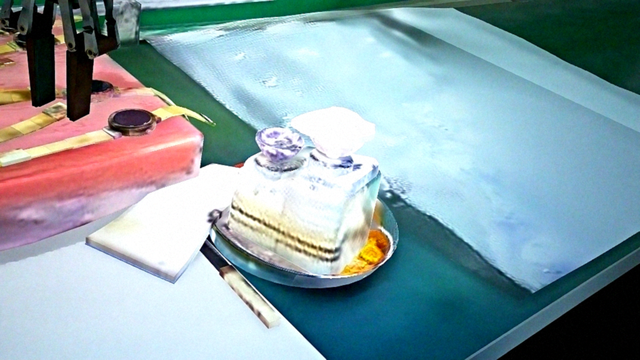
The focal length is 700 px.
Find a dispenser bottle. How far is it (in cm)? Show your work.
Position in the image: (284, 207)
Opposite edges: (235, 185), (373, 215)
Apparent size = sqrt((373 - 235)**2 + (215 - 185)**2) = 141 px
Real size ~ 11.6 cm
Distance from the camera = focal length * real size / apparent size = 700 * 11.6 / 141 = 57.6 cm
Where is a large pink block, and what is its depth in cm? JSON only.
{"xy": [128, 177], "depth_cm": 56.0}
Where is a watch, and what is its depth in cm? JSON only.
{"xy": [17, 129], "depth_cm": 55.2}
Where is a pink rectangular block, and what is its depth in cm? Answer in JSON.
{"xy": [49, 162], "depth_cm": 52.4}
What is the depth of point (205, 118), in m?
0.662
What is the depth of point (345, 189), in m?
0.519
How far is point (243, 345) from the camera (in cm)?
48.5
